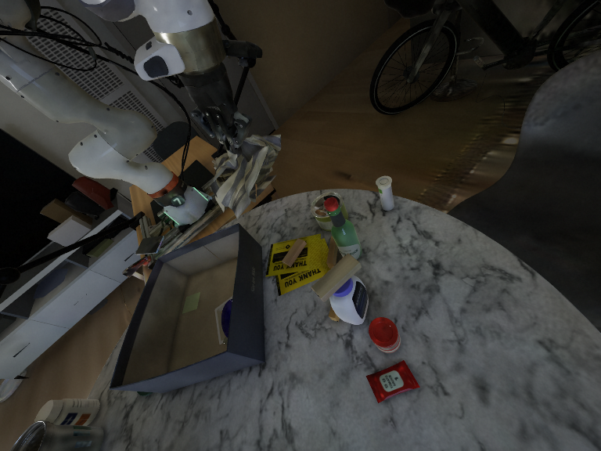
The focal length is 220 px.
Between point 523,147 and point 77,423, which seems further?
point 523,147

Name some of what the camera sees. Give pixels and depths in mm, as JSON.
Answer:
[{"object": "green bottle", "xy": [340, 226], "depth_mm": 426}, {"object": "white bottle", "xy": [350, 313], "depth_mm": 354}, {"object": "spice jar", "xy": [386, 344], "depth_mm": 335}, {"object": "light brown block", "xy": [320, 286], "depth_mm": 316}, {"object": "dark grey box", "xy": [156, 366], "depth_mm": 508}, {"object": "striped cloth", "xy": [250, 172], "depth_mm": 469}]

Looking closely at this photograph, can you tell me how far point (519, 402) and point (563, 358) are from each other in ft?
0.276

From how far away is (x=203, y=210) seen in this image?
2.882 feet

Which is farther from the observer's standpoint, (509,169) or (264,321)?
(509,169)

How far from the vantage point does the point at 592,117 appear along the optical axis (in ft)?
1.900

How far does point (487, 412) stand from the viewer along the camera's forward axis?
290 mm

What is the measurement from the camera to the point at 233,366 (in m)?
0.430

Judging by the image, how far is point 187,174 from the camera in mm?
1286

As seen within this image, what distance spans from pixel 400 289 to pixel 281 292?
0.263 metres

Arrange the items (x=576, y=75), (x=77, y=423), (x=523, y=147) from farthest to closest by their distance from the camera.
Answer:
(x=523, y=147)
(x=576, y=75)
(x=77, y=423)

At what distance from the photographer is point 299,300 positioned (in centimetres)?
49.8

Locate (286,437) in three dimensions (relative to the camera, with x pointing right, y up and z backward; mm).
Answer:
(-22, -347, -359)

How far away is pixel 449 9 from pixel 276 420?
202.9 centimetres

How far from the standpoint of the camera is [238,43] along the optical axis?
1.188 ft

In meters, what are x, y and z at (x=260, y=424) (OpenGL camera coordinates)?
(-0.069, -0.349, -0.384)

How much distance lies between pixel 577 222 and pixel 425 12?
55.40 inches

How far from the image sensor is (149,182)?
734 millimetres
